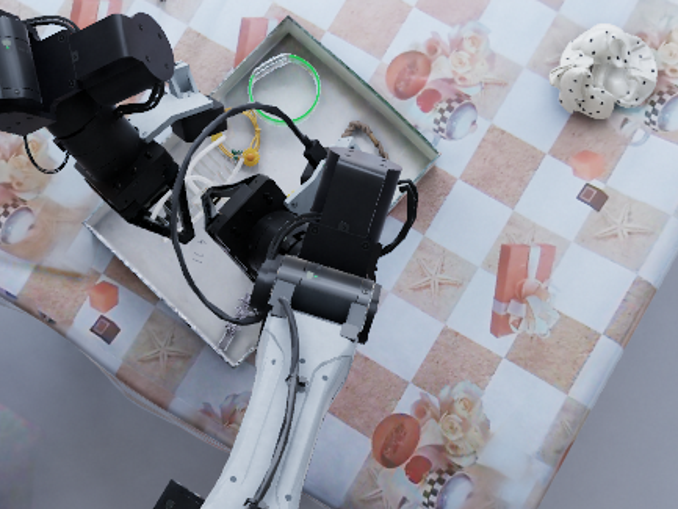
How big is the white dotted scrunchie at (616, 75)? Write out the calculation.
Actual size ≈ 8.2 cm
Opposite edges: (583, 33), (620, 106)
Size in the image = √((620 - 583)² + (106 - 33)²) = 82 px
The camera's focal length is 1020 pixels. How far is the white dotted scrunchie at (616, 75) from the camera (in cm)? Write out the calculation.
Depth = focal length × actual size / size in the image = 1020 × 8.2 / 82 = 102.0 cm
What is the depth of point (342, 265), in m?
0.743
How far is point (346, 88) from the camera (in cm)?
104.5
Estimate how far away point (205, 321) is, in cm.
103.3
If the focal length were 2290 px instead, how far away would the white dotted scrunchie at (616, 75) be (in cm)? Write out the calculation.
Depth = focal length × actual size / size in the image = 2290 × 8.2 / 82 = 229.0 cm
